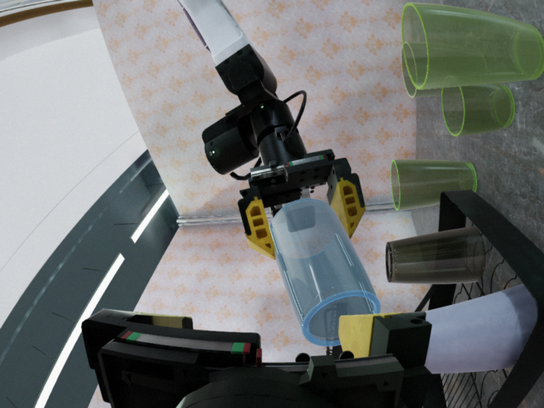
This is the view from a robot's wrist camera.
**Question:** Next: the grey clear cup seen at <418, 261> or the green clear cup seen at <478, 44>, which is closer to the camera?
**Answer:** The green clear cup

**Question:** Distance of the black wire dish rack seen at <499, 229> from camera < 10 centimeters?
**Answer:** Nope

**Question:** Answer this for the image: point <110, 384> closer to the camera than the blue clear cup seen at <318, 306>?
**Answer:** Yep

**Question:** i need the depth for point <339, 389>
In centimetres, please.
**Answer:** 7.3 centimeters

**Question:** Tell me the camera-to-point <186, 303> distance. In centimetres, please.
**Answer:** 83.1 centimeters

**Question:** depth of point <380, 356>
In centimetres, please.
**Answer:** 7.9 centimeters

